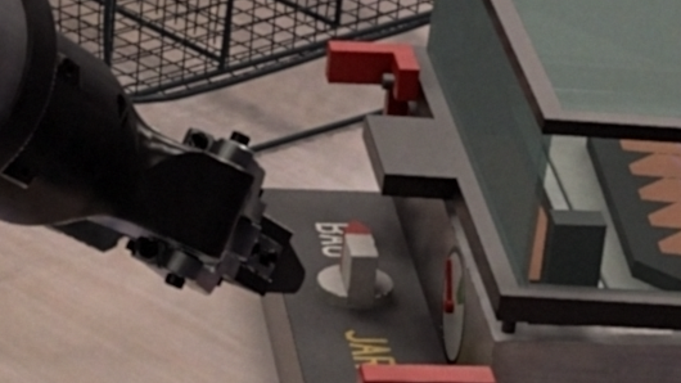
<question>Check which of the point at <4, 19> and the point at <201, 90> is farther from the camera.</question>
<answer>The point at <201, 90> is farther.</answer>
<question>Can you tell how far the point at <106, 12> is from the camera in centimeters? Round it.</question>
<answer>128 cm or so.</answer>
<question>Depth of the point at <528, 338> from the viewer in centimeters? Round it.</question>
<answer>About 106 cm from the camera.</answer>
<question>What distance separates the point at <338, 8> from the camera in centimeters? Round it.</question>
<answer>It's 138 cm away.</answer>
<question>Range to the point at <445, 279> in centimeters? Round it.</question>
<answer>115 cm.</answer>
<question>Is the separation between the point at <406, 160> and the camera under 200 cm?</question>
<answer>yes</answer>
